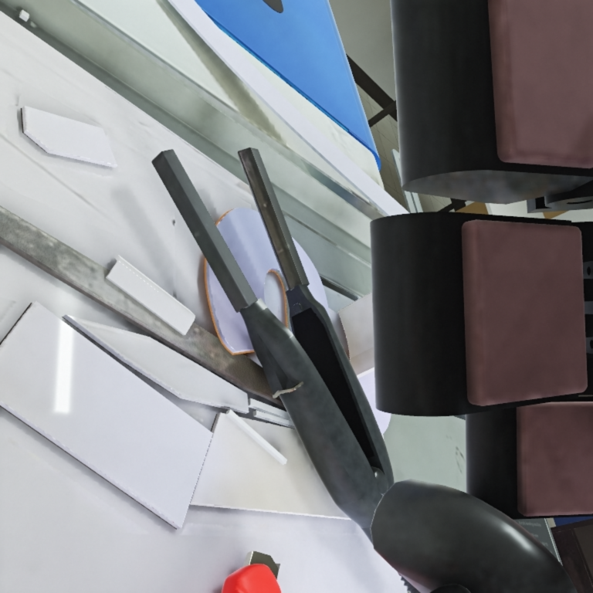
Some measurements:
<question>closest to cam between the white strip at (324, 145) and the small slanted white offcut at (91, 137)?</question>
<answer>Closer: the small slanted white offcut</answer>
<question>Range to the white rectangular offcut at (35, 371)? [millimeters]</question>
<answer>238 millimetres or so.</answer>
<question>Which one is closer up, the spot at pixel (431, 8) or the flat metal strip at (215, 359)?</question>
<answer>The spot at pixel (431, 8), I think.</answer>
